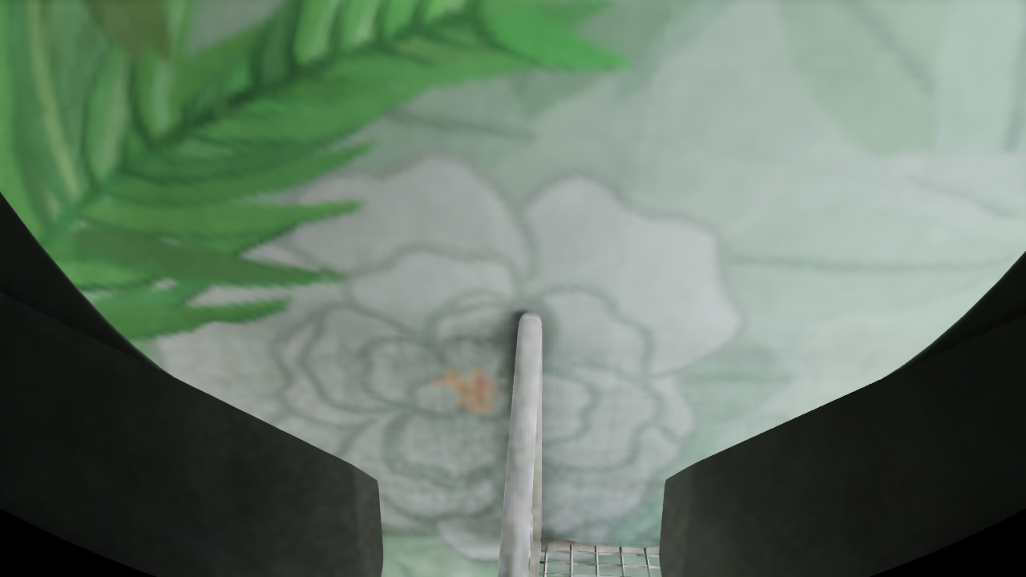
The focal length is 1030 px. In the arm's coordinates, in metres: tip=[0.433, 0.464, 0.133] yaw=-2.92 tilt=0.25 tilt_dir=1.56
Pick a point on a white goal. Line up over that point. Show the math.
White goal: at (522, 485)
Where the gripper would land: (540, 229)
Offset right in the picture ≈ 0.000 m
Offset up in the picture ≈ -0.015 m
Picture right, in the arm's axes = (cos(yaw), sin(yaw)) = (cos(-2.92), sin(-2.92)) = (-0.976, -0.220)
Picture up, in the arm's axes = (-sin(yaw), cos(yaw)) = (0.220, -0.976)
Move = offset right * picture right + offset up * picture up = 0.000 * (-0.976, -0.220) + (-0.015) * (0.220, -0.976) = (-0.003, 0.015) m
Goal = tip + move = (0.433, 0.464) + (-0.003, 0.015) = (0.430, 0.479) m
Distance to move = sqrt((-0.003)^2 + 0.015^2) = 0.015 m
Lined up to begin with (within 0.02 m)? 0.015 < 0.02, so yes
